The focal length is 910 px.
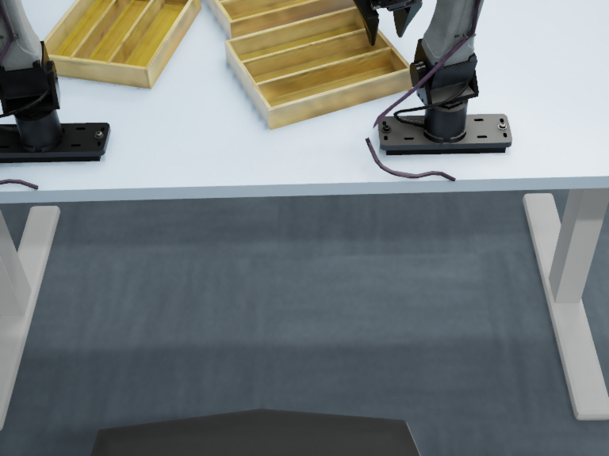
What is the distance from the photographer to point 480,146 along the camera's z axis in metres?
1.37

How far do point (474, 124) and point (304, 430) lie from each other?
0.53 m

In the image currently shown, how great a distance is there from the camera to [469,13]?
1.20 meters

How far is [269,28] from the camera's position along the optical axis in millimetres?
1565

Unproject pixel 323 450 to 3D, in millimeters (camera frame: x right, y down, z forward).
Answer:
(27, 322, 1318)

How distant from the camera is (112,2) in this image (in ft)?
5.39

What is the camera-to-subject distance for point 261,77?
1.52 metres

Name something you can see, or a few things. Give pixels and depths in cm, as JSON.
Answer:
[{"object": "wooden utensil box", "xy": [319, 64], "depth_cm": 154.6}]

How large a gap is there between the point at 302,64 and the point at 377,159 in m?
0.32

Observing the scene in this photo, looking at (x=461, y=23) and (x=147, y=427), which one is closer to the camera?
(x=461, y=23)

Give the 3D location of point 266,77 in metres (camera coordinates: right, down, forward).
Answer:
(-0.065, -0.253, 1.526)

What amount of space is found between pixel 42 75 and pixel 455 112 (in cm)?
60.2

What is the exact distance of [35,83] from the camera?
1324 millimetres

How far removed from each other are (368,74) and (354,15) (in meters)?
0.15

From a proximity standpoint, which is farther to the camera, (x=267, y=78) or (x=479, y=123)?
(x=267, y=78)

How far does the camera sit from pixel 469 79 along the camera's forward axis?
1.32 meters

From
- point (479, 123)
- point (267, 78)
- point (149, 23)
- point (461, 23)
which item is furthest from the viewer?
point (149, 23)

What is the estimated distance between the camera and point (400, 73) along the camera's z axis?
1464 mm
